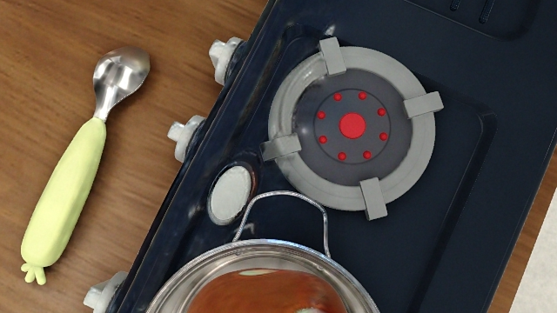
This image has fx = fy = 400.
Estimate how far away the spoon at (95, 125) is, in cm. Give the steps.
Actual span ≈ 14.1 cm
Opposite edges: (26, 272), (133, 46)
Apparent span = √((133 − 26)² + (272 − 46)²) = 250 px
Depth = focal length × actual span ÷ apparent span = 400 × 14.1 ÷ 250 = 22.6 cm
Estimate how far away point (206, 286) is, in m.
0.13
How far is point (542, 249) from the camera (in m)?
0.90
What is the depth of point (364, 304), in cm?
15.6
